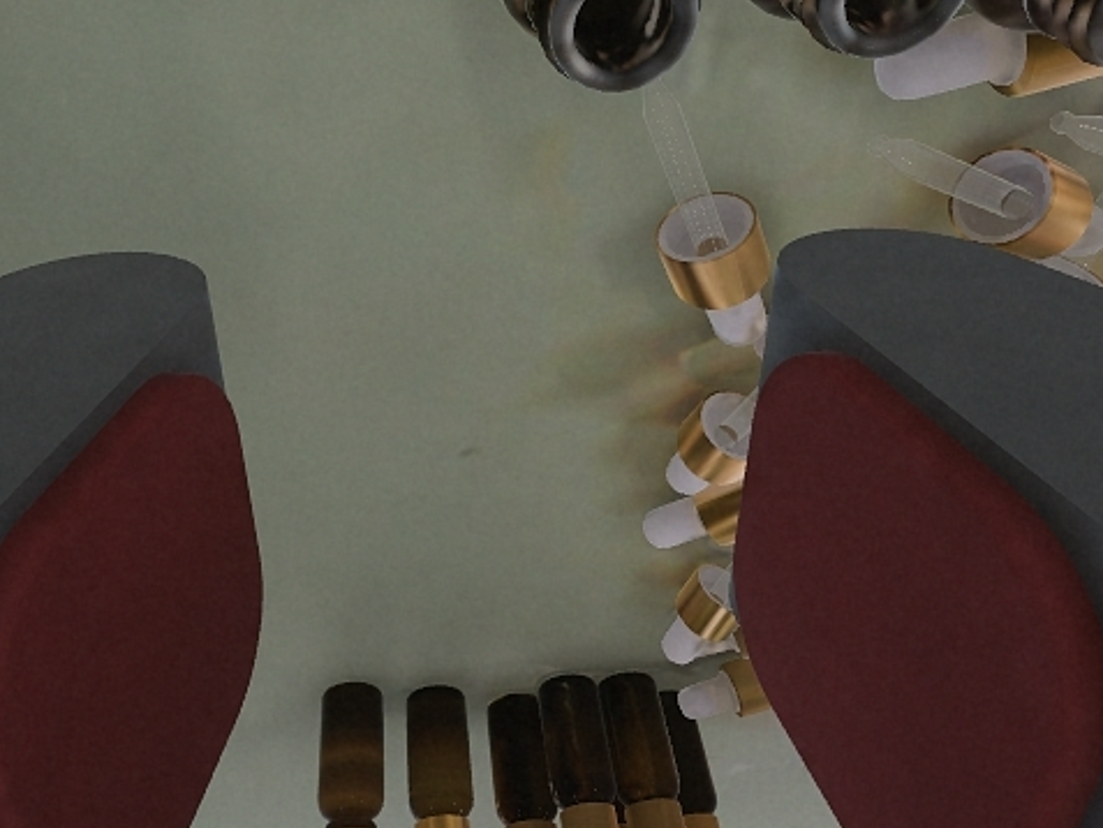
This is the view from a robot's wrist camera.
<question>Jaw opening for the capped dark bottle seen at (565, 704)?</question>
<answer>~2.3cm</answer>
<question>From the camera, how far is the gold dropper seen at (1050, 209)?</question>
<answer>~15.8cm</answer>
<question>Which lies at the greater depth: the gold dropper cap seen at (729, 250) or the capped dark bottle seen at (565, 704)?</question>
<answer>The capped dark bottle</answer>
